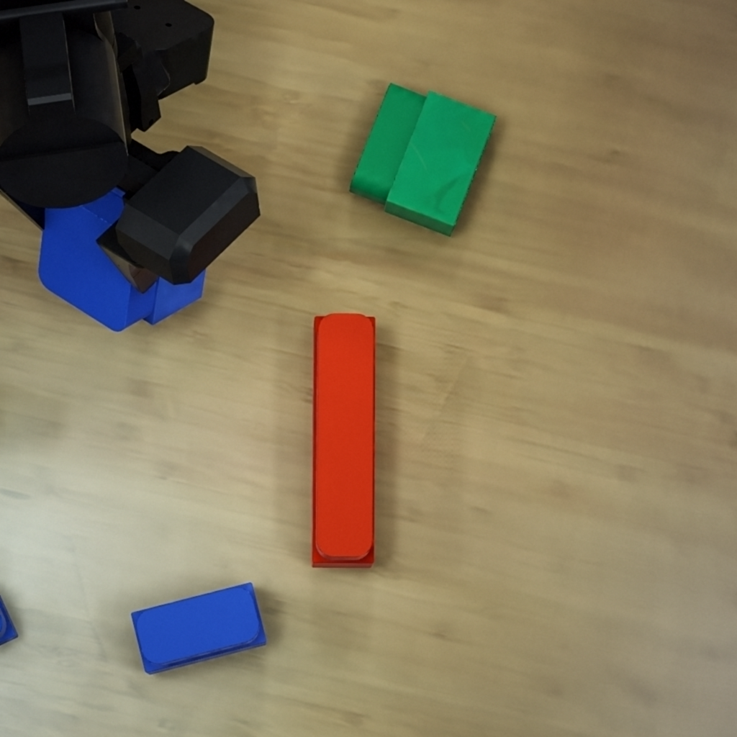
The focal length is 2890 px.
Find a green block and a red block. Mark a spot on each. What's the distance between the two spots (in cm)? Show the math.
Green block: pixel (416, 175), depth ~ 149.9 cm
Red block: pixel (335, 535), depth ~ 144.5 cm
Offset across the image ~ 18.8 cm
Depth offset = 149.9 - 144.5 = 5.4 cm
Total distance = sqrt(offset across the image**2 + depth offset**2) = sqrt(18.8**2 + 5.4**2) = 19.6 cm
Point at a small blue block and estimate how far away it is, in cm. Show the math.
Location: (189, 626)
Edge pixels: (138, 644), (259, 613)
Apparent size = sqrt((259 - 138)**2 + (644 - 613)**2) = 125 px
Real size ~ 6.2 cm
Distance = focal length * real size / apparent size = 2890 * 6.2 / 125 = 143.3 cm
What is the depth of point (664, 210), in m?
1.533
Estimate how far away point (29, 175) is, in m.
1.241
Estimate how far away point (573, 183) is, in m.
1.533
